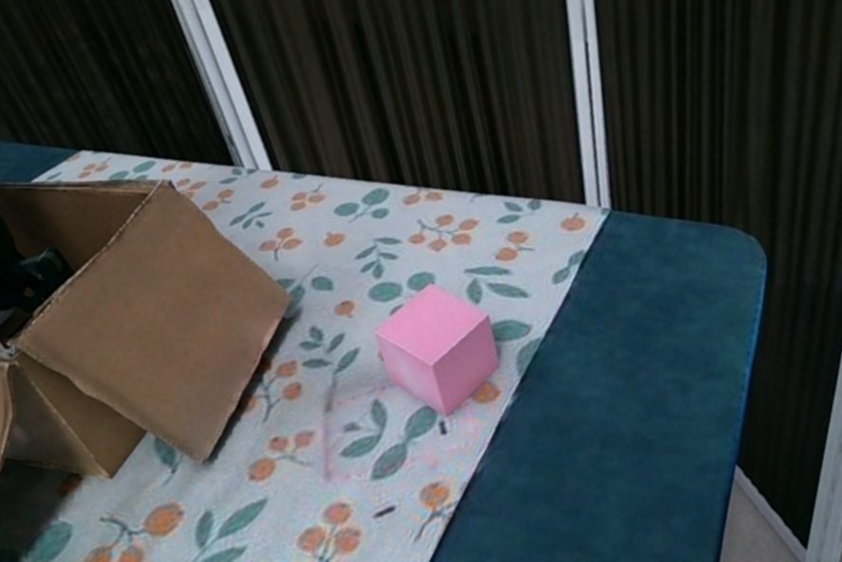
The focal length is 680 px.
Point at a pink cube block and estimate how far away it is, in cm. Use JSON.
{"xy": [444, 359], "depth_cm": 53.1}
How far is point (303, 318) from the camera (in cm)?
68.9
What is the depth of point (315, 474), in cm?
53.1
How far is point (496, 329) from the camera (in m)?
0.628
